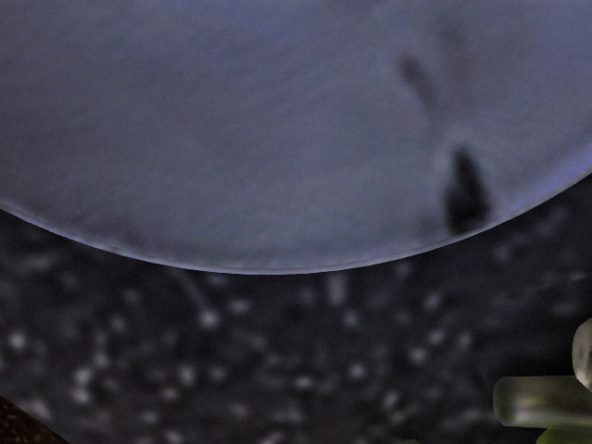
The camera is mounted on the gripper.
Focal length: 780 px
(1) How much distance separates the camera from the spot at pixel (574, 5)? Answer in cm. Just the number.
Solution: 8.2
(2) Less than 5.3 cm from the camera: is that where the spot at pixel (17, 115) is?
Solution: No.
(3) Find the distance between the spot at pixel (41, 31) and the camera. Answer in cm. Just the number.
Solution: 8.5
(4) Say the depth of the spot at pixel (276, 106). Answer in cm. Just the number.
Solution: 8.9
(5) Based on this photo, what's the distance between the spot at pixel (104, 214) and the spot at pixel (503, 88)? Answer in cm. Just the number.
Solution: 4.6
